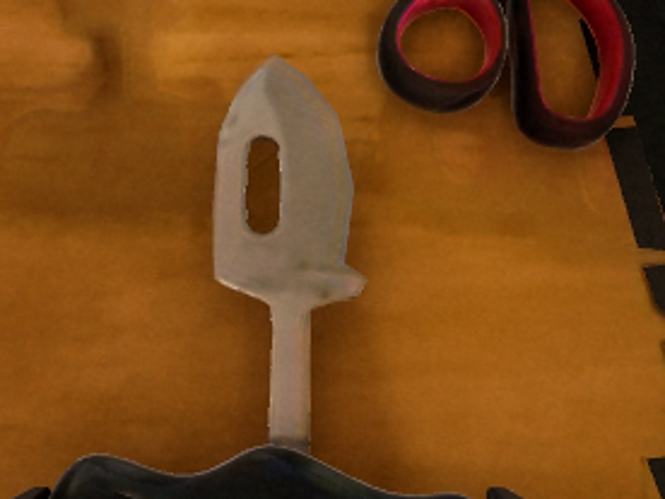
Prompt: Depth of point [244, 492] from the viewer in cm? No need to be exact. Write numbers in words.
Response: nine centimetres

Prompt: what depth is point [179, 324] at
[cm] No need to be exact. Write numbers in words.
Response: fourteen centimetres

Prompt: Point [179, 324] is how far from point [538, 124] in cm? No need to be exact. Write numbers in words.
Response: eleven centimetres

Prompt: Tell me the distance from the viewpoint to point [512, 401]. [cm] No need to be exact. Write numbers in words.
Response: fifteen centimetres

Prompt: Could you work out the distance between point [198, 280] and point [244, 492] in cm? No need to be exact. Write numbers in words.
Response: seven centimetres

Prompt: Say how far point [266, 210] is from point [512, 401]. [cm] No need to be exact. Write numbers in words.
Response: eight centimetres

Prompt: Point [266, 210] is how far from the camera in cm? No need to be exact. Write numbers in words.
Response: sixteen centimetres

